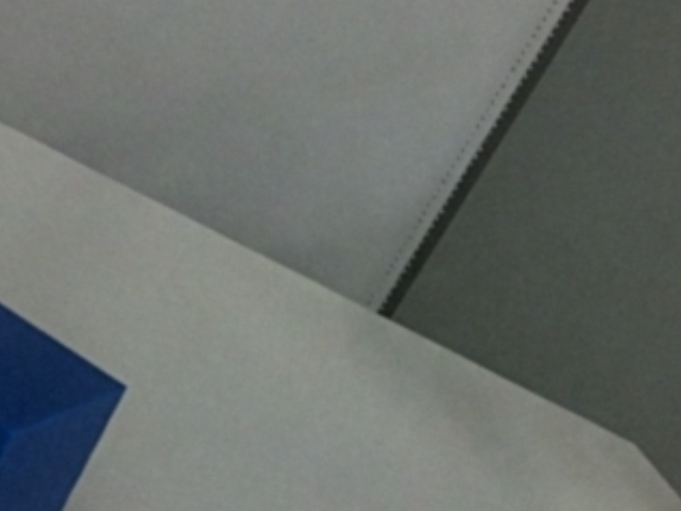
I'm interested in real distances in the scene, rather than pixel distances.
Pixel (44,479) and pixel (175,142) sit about 0.581 m from each other.
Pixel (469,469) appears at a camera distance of 0.485 m.
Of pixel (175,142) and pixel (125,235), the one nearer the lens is pixel (125,235).
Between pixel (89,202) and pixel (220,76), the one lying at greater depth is pixel (220,76).
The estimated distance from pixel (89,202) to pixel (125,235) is 0.037 m.
